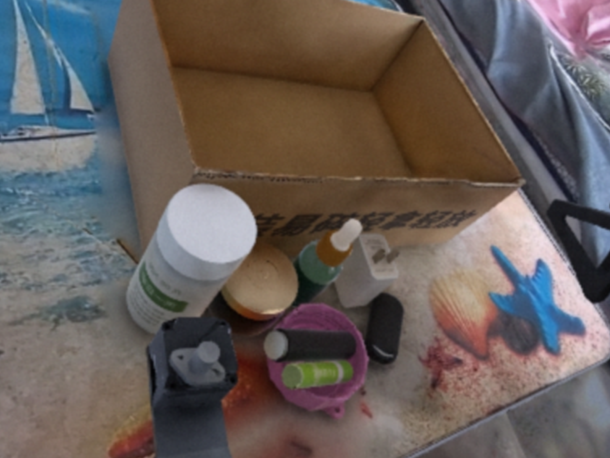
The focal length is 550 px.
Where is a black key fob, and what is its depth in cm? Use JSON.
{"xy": [377, 332], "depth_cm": 42.0}
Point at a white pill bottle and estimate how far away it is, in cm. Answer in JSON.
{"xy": [159, 287], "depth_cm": 31.3}
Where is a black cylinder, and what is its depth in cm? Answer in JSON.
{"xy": [295, 340], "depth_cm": 34.3}
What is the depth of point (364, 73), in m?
0.602
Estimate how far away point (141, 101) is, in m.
0.389
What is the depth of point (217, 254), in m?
0.289
